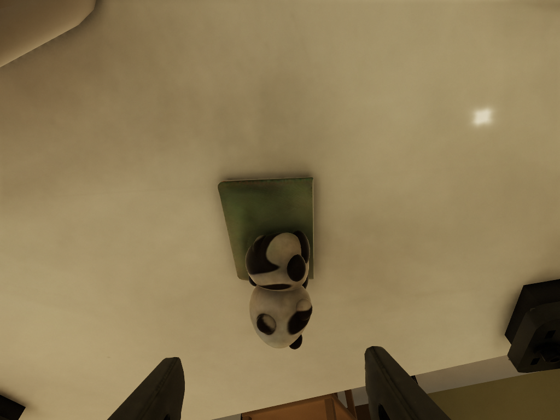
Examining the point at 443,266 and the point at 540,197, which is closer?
the point at 540,197

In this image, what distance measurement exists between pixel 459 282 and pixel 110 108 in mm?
215

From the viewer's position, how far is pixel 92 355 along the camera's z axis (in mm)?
228

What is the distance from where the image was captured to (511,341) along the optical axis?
0.218 meters

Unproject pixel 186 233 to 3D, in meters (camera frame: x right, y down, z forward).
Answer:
(-0.050, 0.013, 0.155)

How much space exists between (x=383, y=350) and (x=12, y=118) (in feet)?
0.536

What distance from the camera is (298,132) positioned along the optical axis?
0.123 meters

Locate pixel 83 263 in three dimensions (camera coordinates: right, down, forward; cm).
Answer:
(-11.3, 3.1, 16.7)

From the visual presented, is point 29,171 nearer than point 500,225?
Yes

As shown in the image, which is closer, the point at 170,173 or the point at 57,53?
the point at 57,53

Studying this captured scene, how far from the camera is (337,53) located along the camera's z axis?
0.105 metres

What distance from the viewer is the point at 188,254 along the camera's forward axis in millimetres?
164

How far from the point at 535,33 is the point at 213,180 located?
0.446 feet

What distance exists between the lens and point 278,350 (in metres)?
0.231

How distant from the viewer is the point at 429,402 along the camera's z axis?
6.8 cm

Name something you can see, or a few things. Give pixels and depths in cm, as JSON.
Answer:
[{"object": "black white panda figurine", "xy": [288, 266], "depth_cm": 13.0}]

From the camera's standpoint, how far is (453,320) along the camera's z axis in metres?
0.211

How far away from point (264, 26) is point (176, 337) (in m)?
0.209
